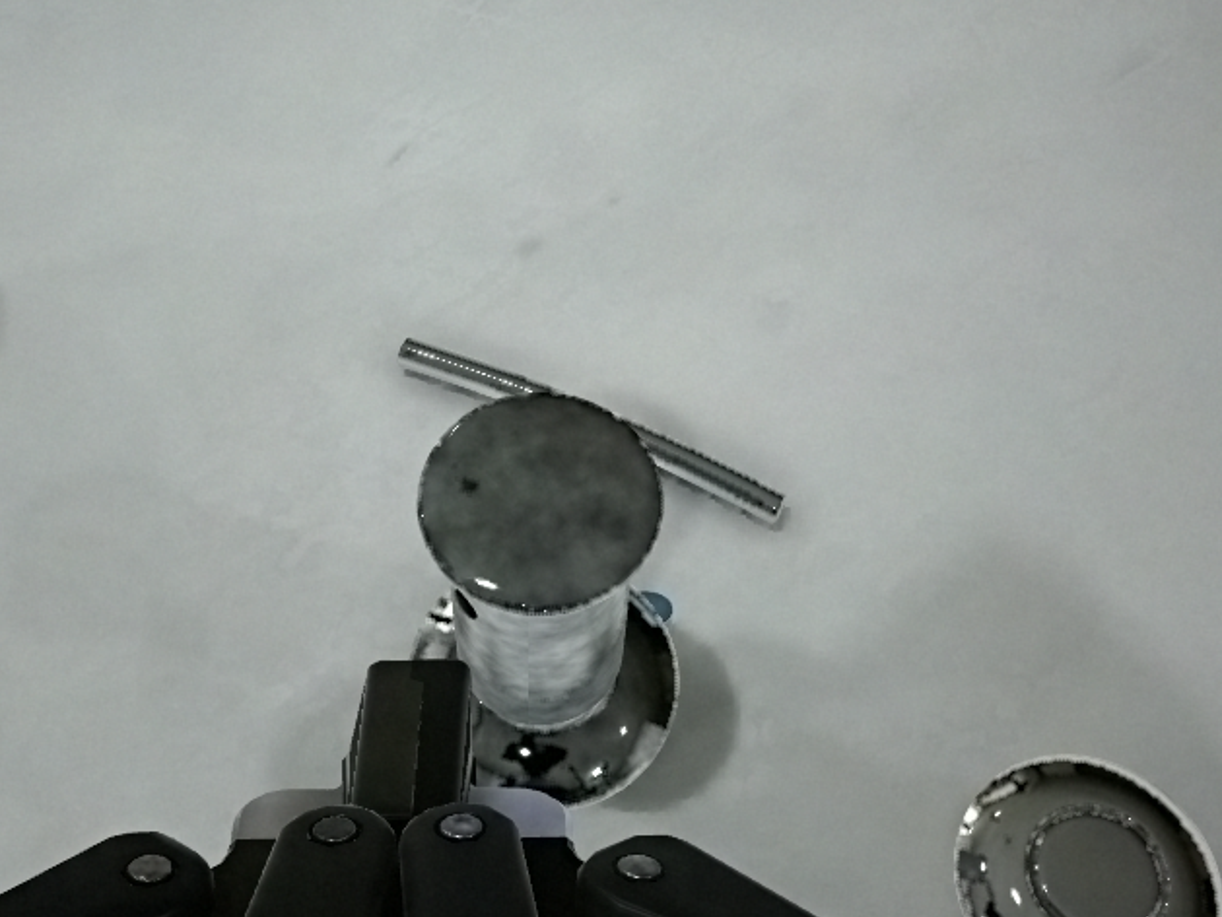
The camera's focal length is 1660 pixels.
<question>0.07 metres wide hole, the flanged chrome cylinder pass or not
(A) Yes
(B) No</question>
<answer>(A) Yes</answer>
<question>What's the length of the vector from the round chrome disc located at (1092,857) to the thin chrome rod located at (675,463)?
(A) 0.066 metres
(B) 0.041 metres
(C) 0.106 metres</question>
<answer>(C) 0.106 metres</answer>
